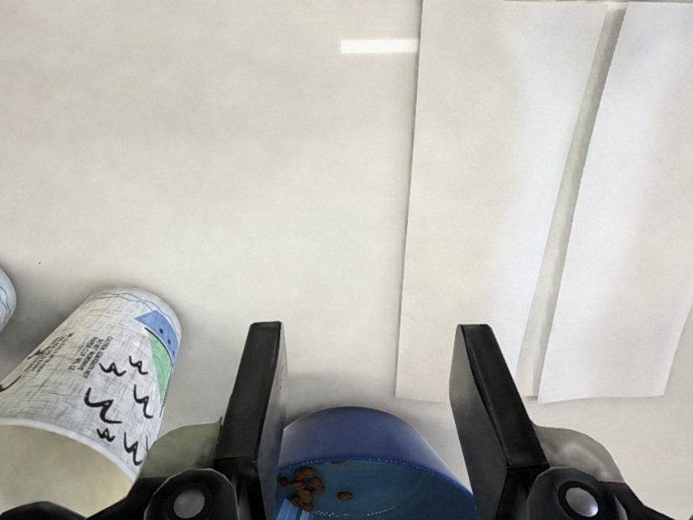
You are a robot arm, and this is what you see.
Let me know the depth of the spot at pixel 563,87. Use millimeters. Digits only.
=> 232
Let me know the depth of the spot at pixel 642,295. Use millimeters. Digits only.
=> 295
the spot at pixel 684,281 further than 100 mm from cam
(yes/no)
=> Yes
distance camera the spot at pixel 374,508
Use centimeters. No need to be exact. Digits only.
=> 39
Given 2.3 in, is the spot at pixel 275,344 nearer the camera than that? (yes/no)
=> No
